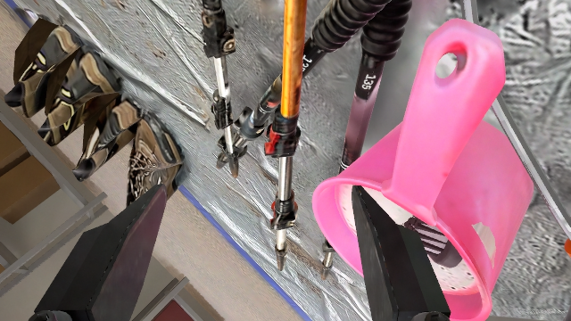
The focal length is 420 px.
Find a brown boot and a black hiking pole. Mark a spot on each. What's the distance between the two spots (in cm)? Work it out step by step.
Brown boot: at (84, 88), depth ≈ 77.6 cm
Black hiking pole: at (345, 25), depth ≈ 26.8 cm
Gap in the image plane ≈ 41.1 cm
Depth gap = 77.6 − 26.8 = 50.8 cm
Total distance = √(gap in the image plane² + depth gap²) = √(41.1² + 50.8²) = 65.3 cm
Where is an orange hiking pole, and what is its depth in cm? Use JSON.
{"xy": [279, 148], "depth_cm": 39.2}
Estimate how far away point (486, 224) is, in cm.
27.4
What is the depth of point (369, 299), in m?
0.116
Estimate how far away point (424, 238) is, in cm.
28.5
